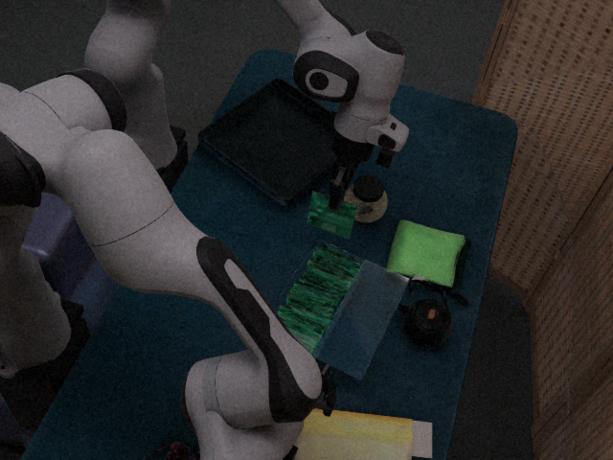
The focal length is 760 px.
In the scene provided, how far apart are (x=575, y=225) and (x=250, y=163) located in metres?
0.94

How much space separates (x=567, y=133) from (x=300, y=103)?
0.69 meters

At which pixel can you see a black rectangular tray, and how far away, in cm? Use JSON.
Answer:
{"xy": [284, 163], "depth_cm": 174.3}

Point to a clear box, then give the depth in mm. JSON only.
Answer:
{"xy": [361, 328], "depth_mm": 1403}

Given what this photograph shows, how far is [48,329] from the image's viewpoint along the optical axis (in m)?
1.35

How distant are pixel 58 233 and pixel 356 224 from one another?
0.62 m

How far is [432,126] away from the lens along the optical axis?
1855mm

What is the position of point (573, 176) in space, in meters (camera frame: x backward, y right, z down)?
(-2.001, 0.699, -0.139)

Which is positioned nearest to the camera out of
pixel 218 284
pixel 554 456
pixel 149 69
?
pixel 218 284

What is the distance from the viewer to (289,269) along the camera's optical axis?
5.168 ft

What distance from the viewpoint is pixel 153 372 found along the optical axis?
141.7cm

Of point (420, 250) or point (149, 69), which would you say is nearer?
point (149, 69)

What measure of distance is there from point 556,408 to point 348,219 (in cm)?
93.0

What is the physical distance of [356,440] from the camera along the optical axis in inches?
53.62

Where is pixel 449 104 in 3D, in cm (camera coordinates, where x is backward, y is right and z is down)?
(-190.3, 35.7, -31.2)

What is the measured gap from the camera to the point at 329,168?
5.607 ft

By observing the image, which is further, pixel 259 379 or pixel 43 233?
pixel 43 233

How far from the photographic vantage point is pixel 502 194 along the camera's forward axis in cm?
174.4

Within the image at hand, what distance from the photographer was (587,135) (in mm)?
1892
